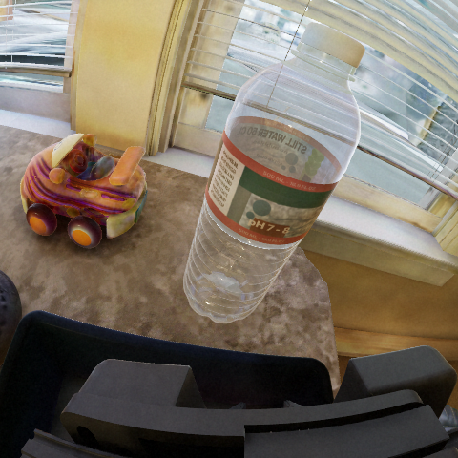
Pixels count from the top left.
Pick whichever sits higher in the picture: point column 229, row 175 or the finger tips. Point column 229, row 175 is higher in the picture.
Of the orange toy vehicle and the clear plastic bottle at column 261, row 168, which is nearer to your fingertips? Closest is the clear plastic bottle.
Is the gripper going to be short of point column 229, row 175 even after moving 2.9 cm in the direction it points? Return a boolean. False
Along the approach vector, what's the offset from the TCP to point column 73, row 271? 6.4 cm or so.
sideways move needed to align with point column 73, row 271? Should be 14.5 cm left.
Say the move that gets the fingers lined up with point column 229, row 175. Shift 1.7 cm left and 12.3 cm up.
